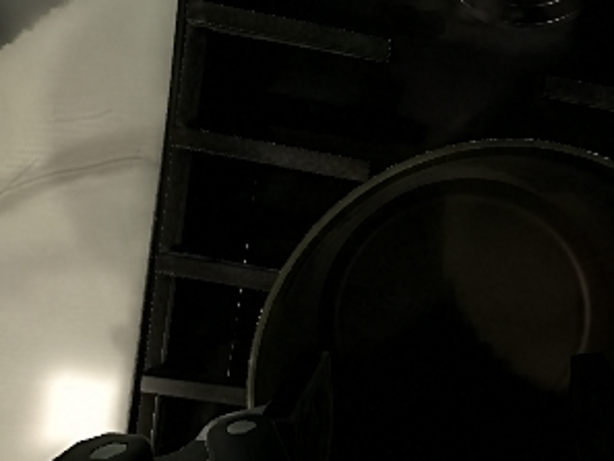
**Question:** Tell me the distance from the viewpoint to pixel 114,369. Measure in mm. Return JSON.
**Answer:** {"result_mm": 360}

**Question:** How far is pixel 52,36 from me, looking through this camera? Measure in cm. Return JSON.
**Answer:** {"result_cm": 35.1}

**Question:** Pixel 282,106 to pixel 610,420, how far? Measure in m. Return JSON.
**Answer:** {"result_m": 0.284}

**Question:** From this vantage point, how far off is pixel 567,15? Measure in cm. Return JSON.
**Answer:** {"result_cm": 33.7}

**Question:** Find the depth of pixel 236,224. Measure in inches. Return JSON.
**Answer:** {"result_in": 14.3}

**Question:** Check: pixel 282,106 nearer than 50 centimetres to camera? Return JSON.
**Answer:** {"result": true}

